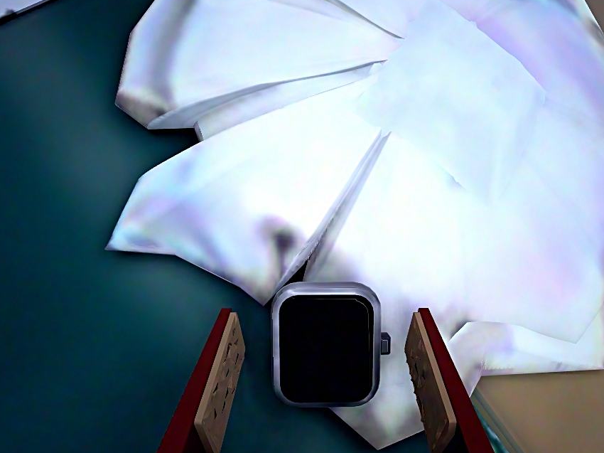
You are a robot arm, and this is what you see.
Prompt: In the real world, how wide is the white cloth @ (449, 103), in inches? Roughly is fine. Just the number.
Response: 3

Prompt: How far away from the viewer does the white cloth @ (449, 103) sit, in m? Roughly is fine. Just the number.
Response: 0.12

